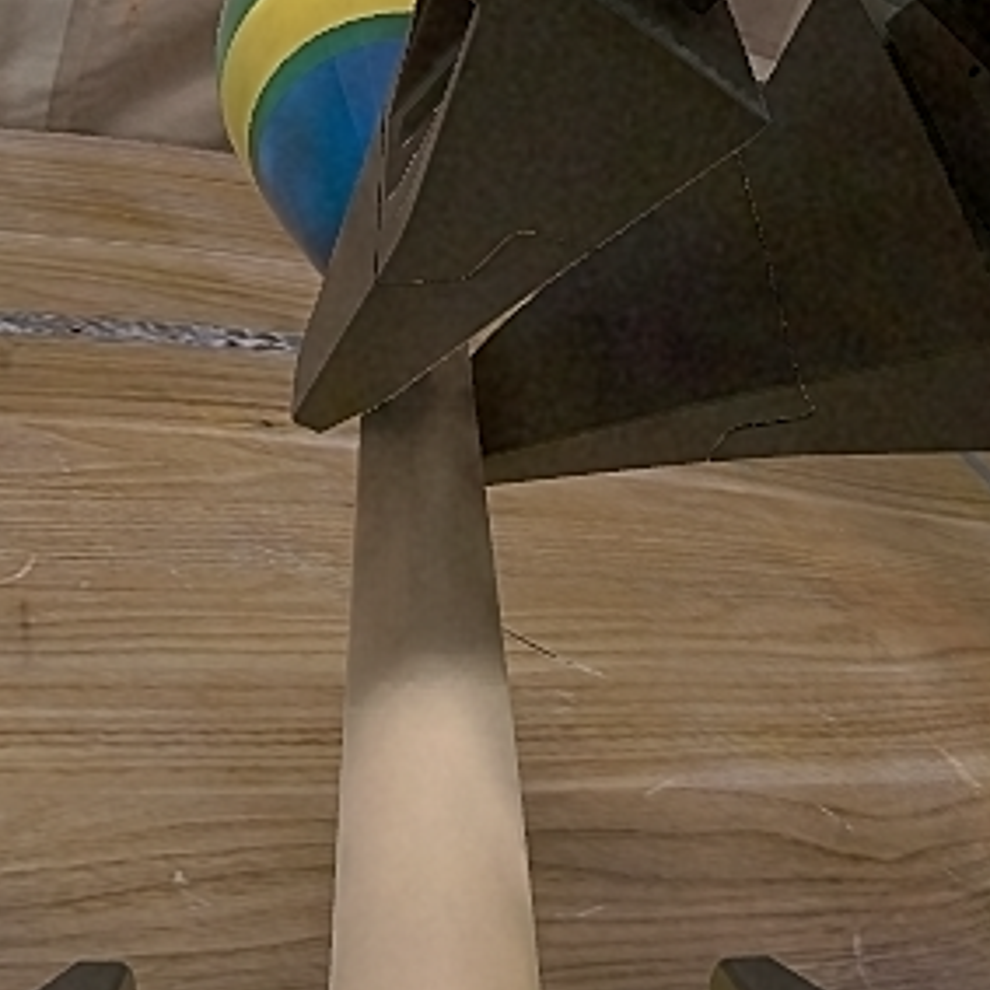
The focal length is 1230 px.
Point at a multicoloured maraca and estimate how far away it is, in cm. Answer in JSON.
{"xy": [432, 967], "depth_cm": 9.0}
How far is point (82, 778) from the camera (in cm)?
30.6
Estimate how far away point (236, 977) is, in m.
0.273
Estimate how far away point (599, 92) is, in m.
0.070
